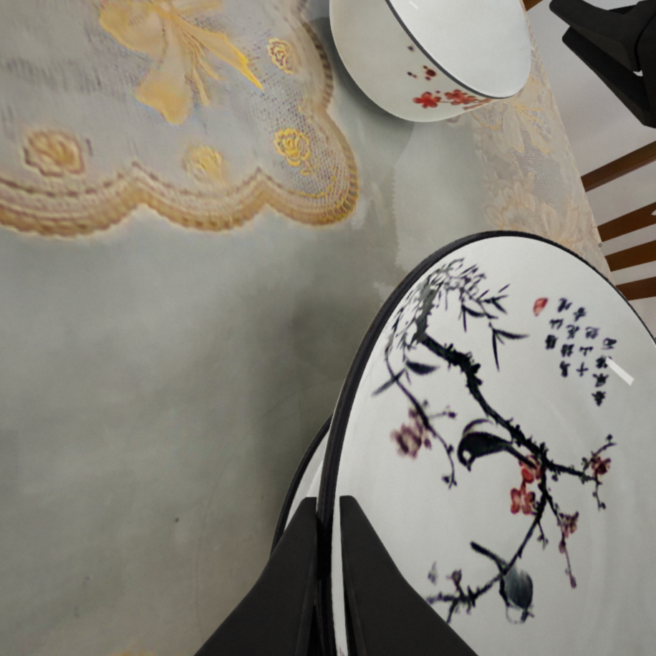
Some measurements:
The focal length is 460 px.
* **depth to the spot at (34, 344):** 16.0 cm
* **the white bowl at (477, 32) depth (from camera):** 29.8 cm
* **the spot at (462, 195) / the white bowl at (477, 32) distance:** 10.3 cm
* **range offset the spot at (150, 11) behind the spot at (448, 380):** 6.0 cm
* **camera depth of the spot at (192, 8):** 22.7 cm
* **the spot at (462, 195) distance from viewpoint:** 32.0 cm
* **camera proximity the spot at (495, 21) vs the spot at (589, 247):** The spot at (495, 21)
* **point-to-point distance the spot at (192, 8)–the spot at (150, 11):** 2.3 cm
